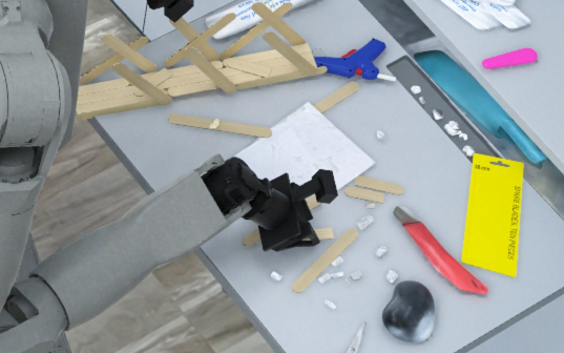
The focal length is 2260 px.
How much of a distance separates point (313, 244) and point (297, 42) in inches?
14.86

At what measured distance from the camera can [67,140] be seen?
3123 millimetres

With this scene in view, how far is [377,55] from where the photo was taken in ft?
11.817

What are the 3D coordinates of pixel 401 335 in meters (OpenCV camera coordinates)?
(0.175, 0.232, 3.305)

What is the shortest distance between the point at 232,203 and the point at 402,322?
1.033ft

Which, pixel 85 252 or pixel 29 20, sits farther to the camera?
pixel 85 252

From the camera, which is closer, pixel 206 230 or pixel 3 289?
pixel 3 289

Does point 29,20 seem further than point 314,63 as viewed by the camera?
No

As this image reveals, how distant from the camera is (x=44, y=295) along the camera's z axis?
119.99 inches

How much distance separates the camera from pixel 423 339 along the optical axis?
3.317 meters

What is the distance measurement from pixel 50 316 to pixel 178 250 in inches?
8.19

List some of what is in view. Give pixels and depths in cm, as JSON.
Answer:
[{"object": "red utility knife", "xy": [444, 265], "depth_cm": 338.7}, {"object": "yellow blade packet", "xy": [484, 203], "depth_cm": 348.0}, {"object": "black computer mouse", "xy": [408, 300], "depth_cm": 331.8}, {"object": "wooden popsicle stick structure", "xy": [272, 68], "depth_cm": 355.0}, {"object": "blue hot glue gun", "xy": [371, 50], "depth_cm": 359.7}]

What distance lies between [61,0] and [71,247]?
1.297 feet

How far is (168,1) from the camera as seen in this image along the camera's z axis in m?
3.388

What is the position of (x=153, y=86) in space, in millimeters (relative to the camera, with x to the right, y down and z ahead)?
(-196, -137, 3454)

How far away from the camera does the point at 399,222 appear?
3433mm

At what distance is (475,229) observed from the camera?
3.449m

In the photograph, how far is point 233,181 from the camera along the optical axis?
3184 millimetres
